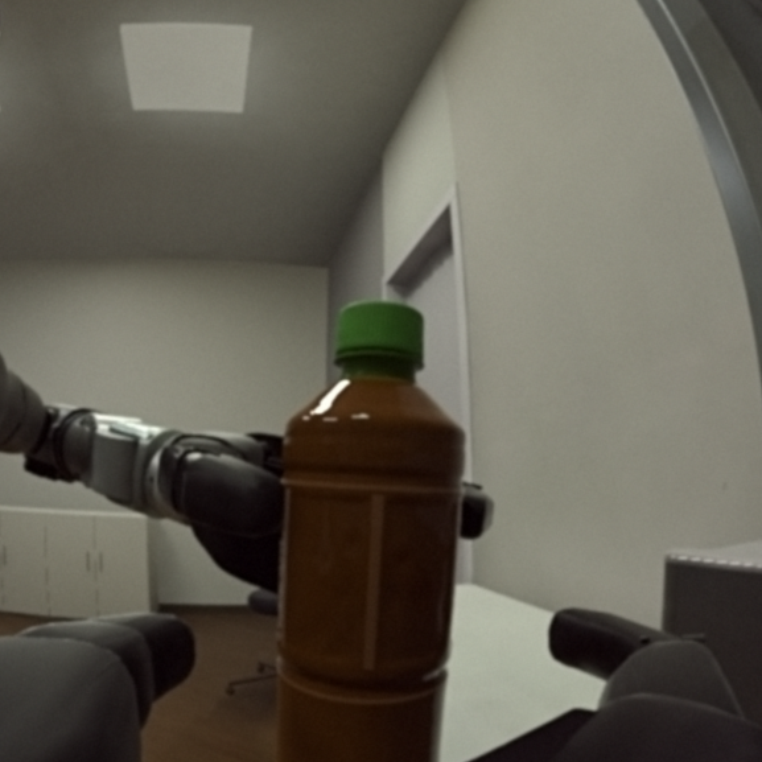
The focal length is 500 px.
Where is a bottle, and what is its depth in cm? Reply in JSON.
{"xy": [391, 550], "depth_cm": 13.6}
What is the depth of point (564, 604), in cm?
105.4
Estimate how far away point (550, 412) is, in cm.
115.8
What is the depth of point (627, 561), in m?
0.869
